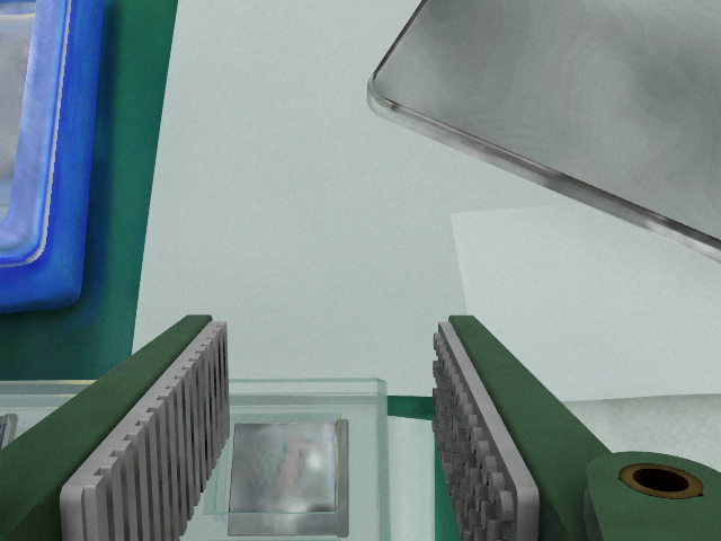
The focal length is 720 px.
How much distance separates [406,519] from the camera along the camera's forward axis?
0.199 meters

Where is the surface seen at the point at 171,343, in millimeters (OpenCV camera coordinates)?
(-29, 11, 112)

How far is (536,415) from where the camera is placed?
0.081 meters

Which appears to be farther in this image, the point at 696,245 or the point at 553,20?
the point at 553,20

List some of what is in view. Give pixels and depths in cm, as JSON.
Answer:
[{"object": "small square plate", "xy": [305, 462], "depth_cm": 17.1}]

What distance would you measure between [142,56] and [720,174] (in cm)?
21.1

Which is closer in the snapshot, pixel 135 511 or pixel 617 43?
pixel 135 511

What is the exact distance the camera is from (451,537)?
0.200 m

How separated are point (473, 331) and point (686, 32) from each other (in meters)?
0.198

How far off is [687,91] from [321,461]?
0.180 meters

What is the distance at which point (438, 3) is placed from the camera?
26.5 cm

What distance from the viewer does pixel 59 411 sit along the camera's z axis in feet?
0.269

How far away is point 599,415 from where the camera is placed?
0.696 ft

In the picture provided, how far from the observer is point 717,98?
0.247m

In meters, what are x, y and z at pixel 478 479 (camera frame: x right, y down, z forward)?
(0.014, 0.024, 0.084)

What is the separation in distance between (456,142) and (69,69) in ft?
0.430

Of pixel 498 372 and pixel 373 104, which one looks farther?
pixel 373 104

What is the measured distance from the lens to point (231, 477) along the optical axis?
16.9cm
